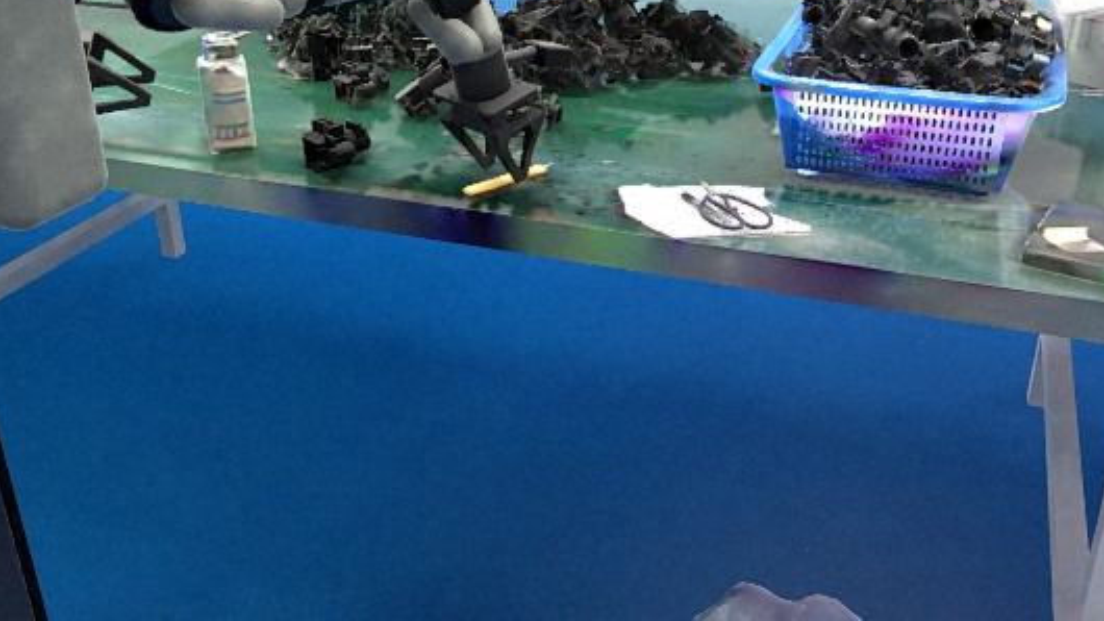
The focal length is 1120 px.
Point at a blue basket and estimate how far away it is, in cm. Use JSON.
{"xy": [807, 161], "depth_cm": 122.4}
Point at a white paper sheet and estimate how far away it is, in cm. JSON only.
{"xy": [636, 201], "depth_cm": 115.5}
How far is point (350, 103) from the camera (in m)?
1.448
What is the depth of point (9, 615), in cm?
83.1
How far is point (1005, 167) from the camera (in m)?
1.124
